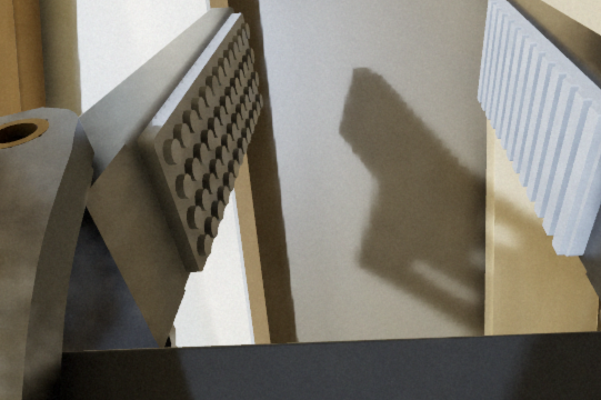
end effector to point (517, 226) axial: 8 mm.
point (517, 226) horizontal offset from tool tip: Right by 47 mm.
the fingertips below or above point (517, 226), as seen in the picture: Above.
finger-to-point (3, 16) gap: 91 mm.
